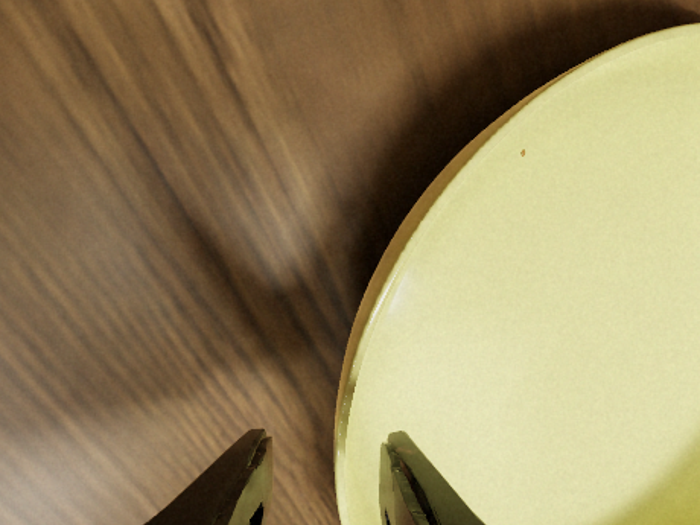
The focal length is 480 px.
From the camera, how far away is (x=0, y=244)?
0.089m

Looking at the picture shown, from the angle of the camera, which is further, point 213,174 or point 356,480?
point 356,480

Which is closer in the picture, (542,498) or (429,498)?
(429,498)

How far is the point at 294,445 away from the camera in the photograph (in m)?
0.128

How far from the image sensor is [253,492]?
0.238ft

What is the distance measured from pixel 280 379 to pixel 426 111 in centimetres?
7.4

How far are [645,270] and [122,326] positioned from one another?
0.149m

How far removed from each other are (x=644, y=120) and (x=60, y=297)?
149 mm

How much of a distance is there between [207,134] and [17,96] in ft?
0.106

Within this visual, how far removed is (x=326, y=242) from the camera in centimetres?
11.3

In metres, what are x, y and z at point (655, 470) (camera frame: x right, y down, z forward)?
(0.119, 0.081, 0.190)

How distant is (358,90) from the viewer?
0.104 metres

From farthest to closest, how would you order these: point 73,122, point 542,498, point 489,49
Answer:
point 542,498 → point 489,49 → point 73,122

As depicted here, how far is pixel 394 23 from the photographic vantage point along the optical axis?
0.103 meters

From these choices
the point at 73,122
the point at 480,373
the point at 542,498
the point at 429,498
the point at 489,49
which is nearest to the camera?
the point at 429,498

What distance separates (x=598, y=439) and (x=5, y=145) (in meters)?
0.190

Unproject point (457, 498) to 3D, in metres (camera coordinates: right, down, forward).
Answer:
(0.014, 0.032, 0.065)

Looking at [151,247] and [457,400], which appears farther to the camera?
[457,400]

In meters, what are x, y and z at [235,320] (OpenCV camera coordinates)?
(-0.027, 0.013, 0.111)

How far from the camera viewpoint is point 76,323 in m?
0.098

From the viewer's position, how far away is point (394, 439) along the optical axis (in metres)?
0.087

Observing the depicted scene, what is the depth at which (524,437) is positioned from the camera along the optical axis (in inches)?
6.10
